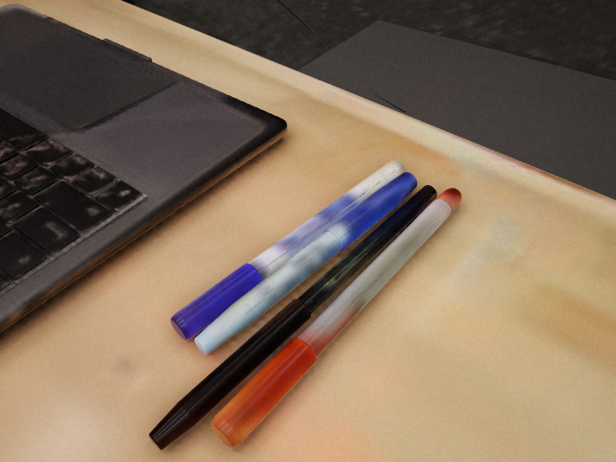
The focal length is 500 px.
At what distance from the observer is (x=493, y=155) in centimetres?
27.8

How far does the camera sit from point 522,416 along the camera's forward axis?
17.1 cm

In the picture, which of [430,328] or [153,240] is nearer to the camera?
[430,328]

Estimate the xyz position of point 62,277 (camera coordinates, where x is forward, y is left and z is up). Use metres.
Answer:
(0.207, 0.102, -0.019)

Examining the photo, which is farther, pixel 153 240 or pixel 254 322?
pixel 153 240

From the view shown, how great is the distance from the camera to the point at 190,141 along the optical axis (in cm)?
27.8

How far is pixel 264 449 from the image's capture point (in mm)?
166

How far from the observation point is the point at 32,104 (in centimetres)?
30.5

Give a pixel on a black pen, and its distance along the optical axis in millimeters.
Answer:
(343, 270), 210 millimeters

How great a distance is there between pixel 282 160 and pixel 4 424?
177 millimetres

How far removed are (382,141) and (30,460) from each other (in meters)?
0.23

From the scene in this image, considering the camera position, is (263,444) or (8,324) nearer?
(263,444)

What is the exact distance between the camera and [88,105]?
0.992 ft

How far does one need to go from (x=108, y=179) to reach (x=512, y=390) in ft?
0.67

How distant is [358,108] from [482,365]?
186 millimetres

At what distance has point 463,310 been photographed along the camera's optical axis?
0.20 m

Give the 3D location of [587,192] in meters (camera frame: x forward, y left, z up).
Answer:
(0.253, -0.140, 0.019)

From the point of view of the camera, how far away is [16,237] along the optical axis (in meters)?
0.22
